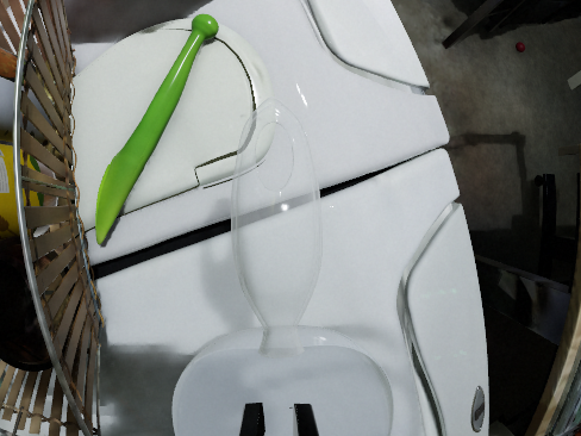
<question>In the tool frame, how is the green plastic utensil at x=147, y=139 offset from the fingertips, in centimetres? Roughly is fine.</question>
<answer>9 centimetres to the left, 13 centimetres up and 9 centimetres forward</answer>
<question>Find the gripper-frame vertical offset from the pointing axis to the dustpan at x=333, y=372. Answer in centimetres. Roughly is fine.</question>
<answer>5 centimetres down</answer>
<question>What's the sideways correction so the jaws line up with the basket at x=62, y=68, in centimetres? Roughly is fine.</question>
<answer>15 centimetres to the left</answer>
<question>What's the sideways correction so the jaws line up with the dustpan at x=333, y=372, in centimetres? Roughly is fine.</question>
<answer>4 centimetres to the right</answer>
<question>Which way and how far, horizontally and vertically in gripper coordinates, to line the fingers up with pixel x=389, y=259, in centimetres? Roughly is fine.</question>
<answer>9 centimetres to the right and 4 centimetres up</answer>
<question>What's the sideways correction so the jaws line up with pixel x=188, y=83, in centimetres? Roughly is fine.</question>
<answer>6 centimetres to the left</answer>
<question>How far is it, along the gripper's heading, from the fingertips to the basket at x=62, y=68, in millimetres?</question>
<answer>70 millimetres</answer>
